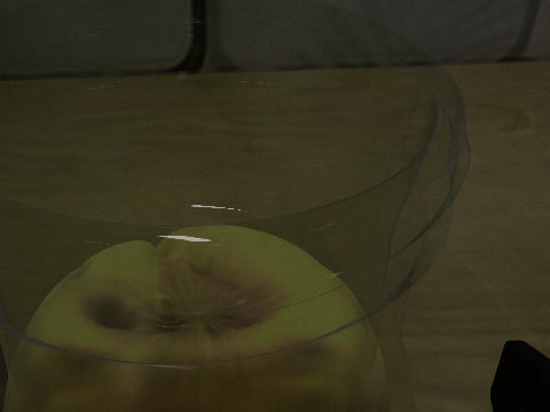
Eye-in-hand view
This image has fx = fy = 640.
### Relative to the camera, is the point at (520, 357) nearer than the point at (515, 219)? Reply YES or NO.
YES.

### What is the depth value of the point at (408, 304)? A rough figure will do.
Approximately 0.22 m.

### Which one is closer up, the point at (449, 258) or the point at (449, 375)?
The closer one is the point at (449, 375).

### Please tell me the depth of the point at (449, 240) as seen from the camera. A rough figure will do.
About 0.24 m.

